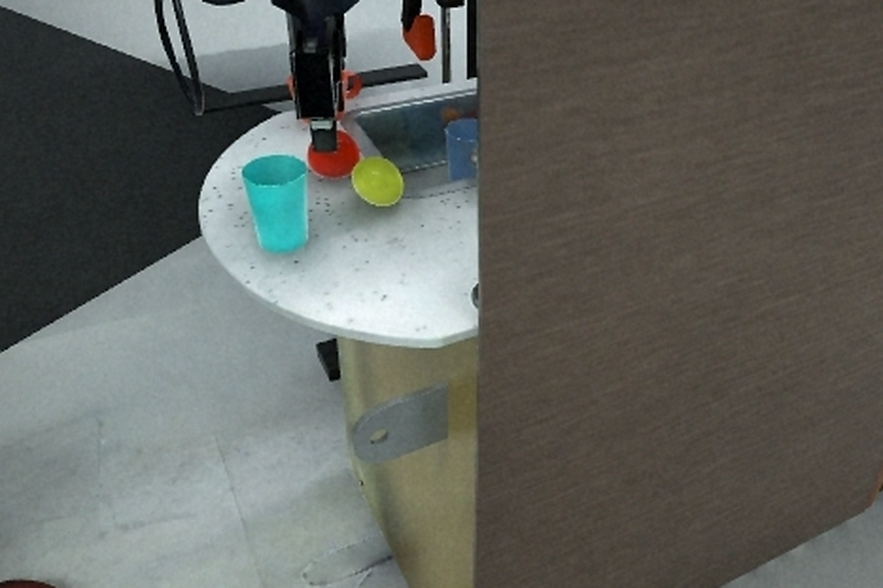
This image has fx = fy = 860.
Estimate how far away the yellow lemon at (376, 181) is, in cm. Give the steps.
True span ~ 4.4 cm
Opposite edges: (352, 181), (402, 181)
Apparent span = 402 - 352 = 50 px
Depth = focal length * true span / apparent span = 860 * 4.4 / 50 = 75.7 cm
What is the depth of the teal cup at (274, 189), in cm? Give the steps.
True span ~ 7.8 cm
Opposite edges: (273, 155), (276, 253)
Apparent span = sqrt((276 - 273)**2 + (253 - 155)**2) = 98 px
Depth = focal length * true span / apparent span = 860 * 7.8 / 98 = 68.4 cm
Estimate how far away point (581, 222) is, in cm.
61.6
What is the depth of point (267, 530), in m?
1.14
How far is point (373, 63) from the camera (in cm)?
236.4
